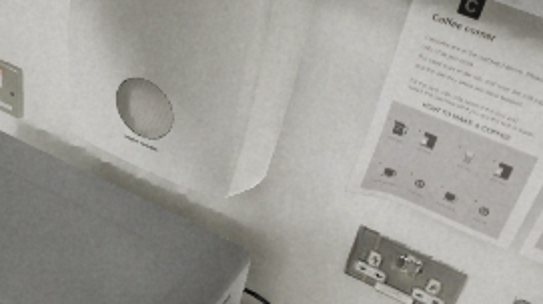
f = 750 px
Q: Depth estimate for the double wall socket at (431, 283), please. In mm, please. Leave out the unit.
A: 948
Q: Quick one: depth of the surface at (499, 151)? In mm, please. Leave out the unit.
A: 835
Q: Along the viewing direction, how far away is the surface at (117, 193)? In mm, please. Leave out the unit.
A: 910
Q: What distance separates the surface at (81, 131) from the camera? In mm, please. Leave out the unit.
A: 922
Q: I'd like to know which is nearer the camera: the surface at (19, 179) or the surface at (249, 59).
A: surface at (249, 59)
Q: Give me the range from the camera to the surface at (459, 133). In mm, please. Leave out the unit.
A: 846
